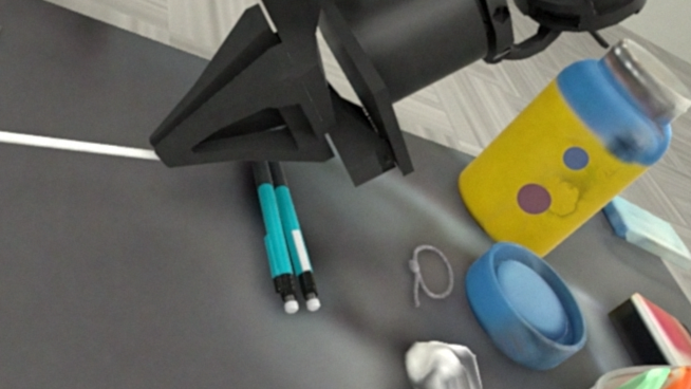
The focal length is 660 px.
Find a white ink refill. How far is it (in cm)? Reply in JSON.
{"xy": [23, 140], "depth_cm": 26.5}
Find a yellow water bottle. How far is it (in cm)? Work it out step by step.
Pixel: (572, 160)
Edge pixels: (489, 236), (662, 63)
Size in the image = sqrt((662 - 489)^2 + (236 - 63)^2) = 245 px
True size: about 19.9 cm
Distance = focal length * true size / size in the image = 660 * 19.9 / 245 = 53.6 cm
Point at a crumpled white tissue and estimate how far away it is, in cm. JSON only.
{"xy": [434, 368], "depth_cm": 37.4}
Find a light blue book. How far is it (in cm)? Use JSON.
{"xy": [642, 229], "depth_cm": 72.8}
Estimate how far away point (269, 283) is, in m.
0.376
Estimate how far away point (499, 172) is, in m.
0.543
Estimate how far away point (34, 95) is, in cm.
37.4
